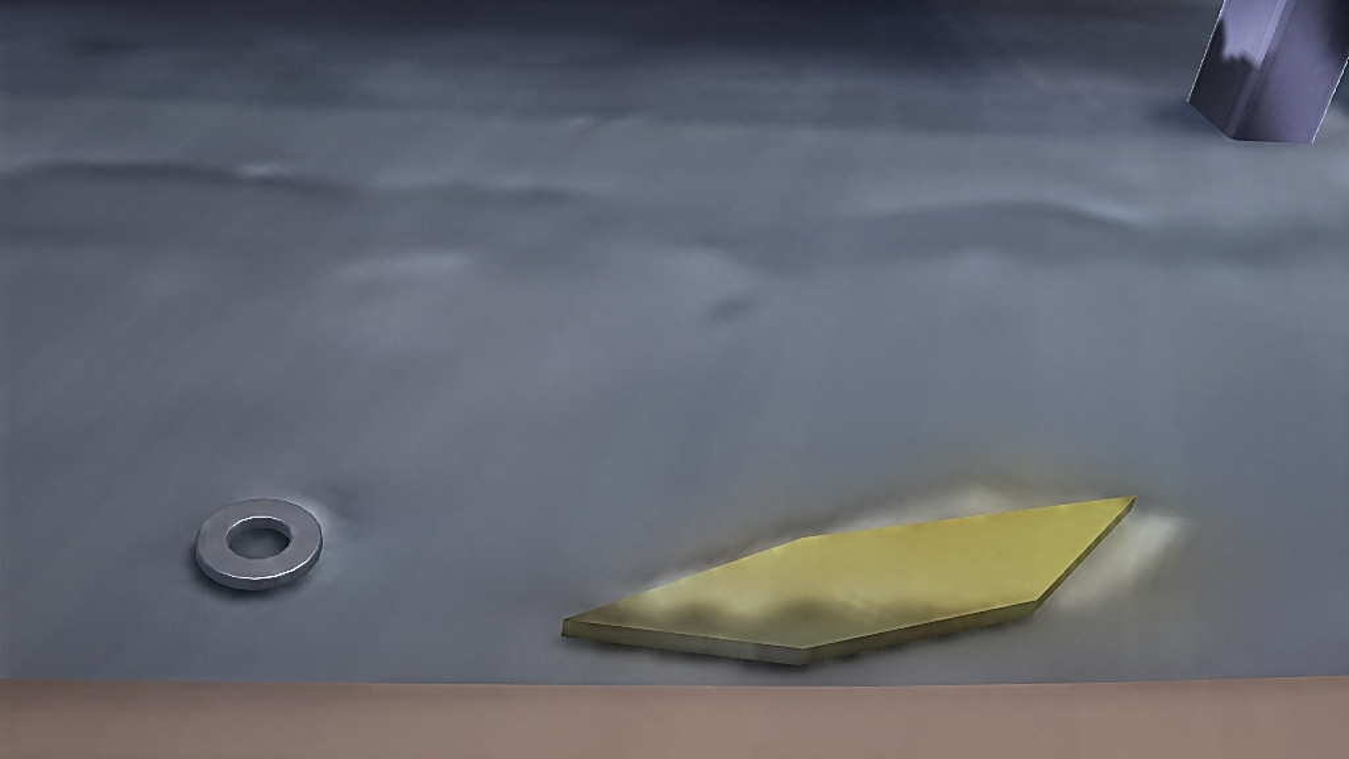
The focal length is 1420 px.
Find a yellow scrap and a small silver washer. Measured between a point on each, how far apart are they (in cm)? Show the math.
Yellow scrap: pixel (947, 558), depth ≈ 19.8 cm
Small silver washer: pixel (256, 513), depth ≈ 18.9 cm
Offset in the image plane ≈ 9.4 cm
Depth offset = 19.8 − 18.9 = 0.9 cm
Straight-line distance = √(offset in the image plane² + depth offset²) = √(9.4² + 0.9²) = 9.4 cm
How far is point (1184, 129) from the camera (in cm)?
35.1
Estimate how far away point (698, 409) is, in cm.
22.7
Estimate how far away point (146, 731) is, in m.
0.139
